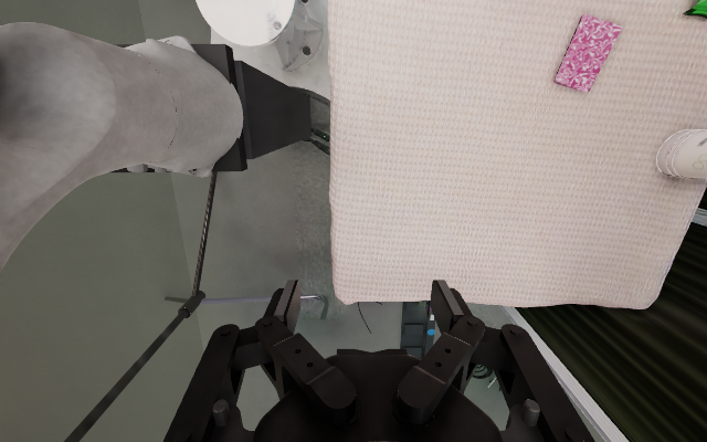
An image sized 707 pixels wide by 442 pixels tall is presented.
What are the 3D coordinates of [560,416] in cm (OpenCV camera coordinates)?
(7.1, 6.6, 9.9)

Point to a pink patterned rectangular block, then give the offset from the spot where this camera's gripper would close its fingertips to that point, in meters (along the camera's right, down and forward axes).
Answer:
[579,53], offset (0.309, -0.279, 0.214)

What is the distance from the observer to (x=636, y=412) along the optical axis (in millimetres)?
529

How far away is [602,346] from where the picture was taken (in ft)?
2.05

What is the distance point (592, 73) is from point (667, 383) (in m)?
0.54

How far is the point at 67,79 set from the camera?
0.20 metres

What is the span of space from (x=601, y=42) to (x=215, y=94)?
0.53 meters

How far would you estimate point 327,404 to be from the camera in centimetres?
9.5

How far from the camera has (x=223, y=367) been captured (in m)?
0.12

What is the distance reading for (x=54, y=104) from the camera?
19.1cm

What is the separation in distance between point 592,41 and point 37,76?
60.0 centimetres

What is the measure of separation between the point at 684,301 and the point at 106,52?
931 millimetres

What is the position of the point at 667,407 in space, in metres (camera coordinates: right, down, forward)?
(0.537, 0.318, 0.496)

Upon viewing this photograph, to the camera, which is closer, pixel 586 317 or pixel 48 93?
pixel 48 93

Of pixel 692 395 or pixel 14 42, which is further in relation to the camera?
pixel 692 395

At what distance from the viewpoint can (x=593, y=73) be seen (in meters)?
0.42

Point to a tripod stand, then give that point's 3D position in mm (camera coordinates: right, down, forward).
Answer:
(80, 429), at (-529, 403, 561)

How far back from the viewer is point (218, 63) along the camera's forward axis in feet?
1.29

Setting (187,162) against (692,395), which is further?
(692,395)
